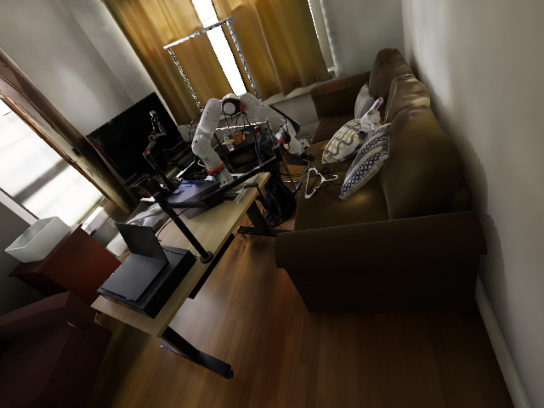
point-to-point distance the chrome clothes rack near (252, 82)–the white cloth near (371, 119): 94 centimeters
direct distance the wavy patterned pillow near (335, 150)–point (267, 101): 167 centimeters
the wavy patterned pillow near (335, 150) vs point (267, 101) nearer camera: the wavy patterned pillow near (335, 150)
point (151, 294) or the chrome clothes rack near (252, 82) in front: point (151, 294)
